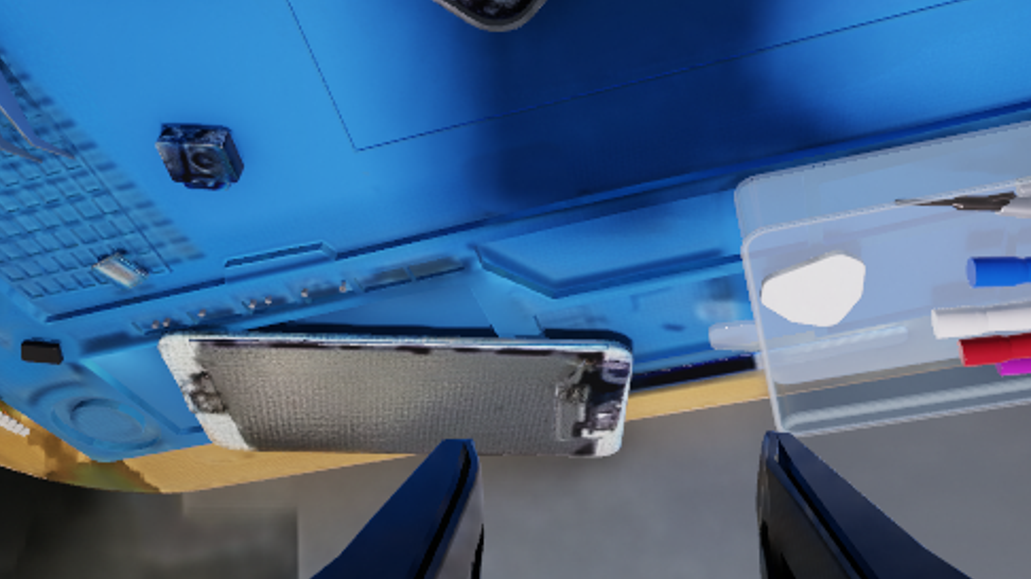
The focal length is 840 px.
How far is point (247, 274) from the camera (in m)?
0.247
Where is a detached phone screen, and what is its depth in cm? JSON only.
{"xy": [535, 414], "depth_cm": 29.5}
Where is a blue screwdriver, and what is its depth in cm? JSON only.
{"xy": [989, 268], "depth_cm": 23.1}
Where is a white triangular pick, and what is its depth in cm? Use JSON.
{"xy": [805, 291], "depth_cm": 24.3}
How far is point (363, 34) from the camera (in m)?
0.193
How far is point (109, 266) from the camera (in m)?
0.243
